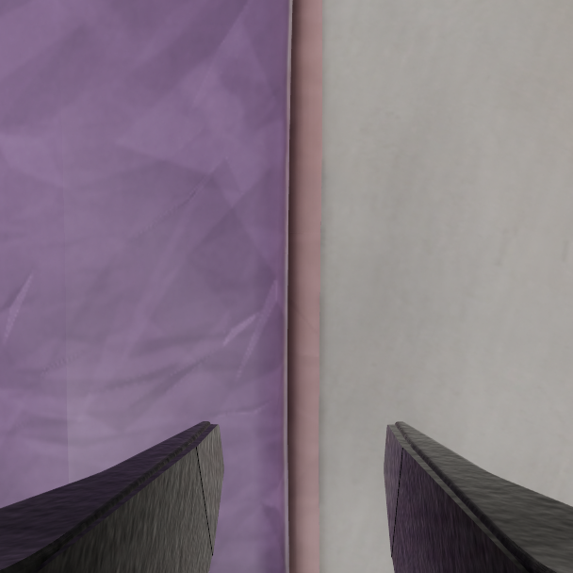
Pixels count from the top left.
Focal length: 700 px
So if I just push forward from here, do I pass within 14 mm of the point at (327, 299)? no
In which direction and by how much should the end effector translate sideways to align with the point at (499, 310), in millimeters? right by 49 mm
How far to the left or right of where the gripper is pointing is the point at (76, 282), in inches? left by 2.2 in
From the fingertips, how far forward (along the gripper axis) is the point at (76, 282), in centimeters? 6.0 cm
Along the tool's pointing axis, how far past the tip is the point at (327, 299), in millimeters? 65 mm
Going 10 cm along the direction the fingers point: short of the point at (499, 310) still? no
